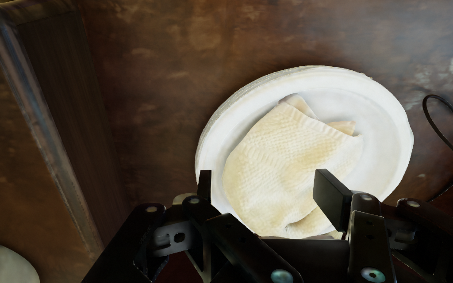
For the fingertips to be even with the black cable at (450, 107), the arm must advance 14 cm.
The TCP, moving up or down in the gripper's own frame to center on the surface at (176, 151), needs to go 3 cm down.
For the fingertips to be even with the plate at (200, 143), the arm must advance 13 cm.
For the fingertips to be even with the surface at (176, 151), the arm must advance 17 cm.
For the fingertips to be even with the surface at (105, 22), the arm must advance 12 cm.
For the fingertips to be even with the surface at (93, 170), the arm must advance 10 cm.
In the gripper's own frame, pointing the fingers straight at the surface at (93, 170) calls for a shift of 16 cm to the left and 3 cm down.
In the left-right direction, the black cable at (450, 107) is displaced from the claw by 26 cm to the right.
